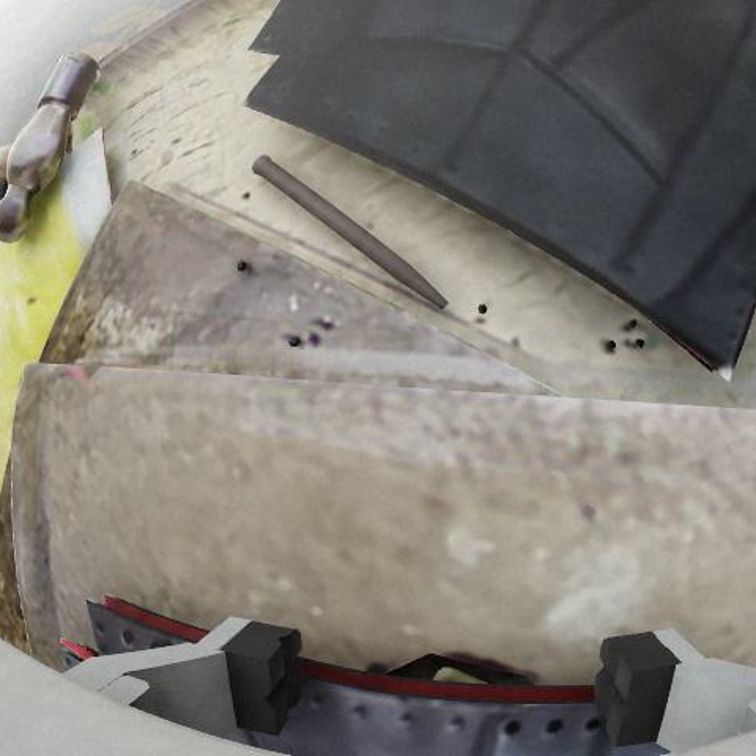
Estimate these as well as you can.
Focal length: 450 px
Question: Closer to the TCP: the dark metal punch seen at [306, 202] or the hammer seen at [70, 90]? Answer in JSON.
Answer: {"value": "dark metal punch"}

